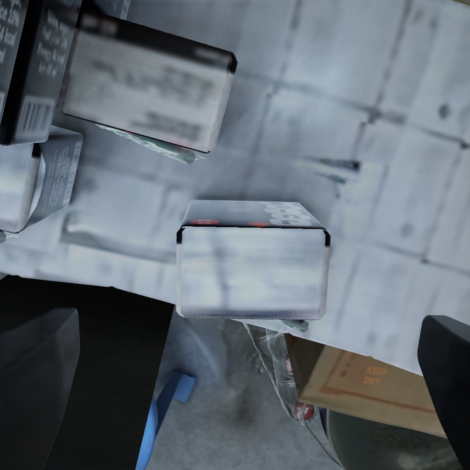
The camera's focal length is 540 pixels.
Measure the sideways offset of the juice carton at column 223, row 240 from the jaws. Give it in m.
Left 0.005 m
How much further along its pointing direction must the tool tip go to reach the level of the surface at column 257, row 114 in m?
About 0.129 m
To have my jaws aim straight at the surface at column 394, row 360, which way in my camera view: up or down?
Down
How far left/right must the TCP travel to sit in line with the surface at column 24, row 261 in m?
Left 0.090 m
Can you confirm the surface at column 394, row 360 lies to the right of the end effector?
Yes
Move the end effector until it points at the surface at column 257, row 114 — how far in each direction, sideways and vertical in m?
Right 0.011 m, up 0.030 m
Looking down the gripper's axis, how far ahead of the tips is the juice carton at column 223, row 240 in m?
About 0.065 m
Along the gripper's pointing direction, would the surface at column 24, row 261 lie beyond a 0.2 m advance?
No
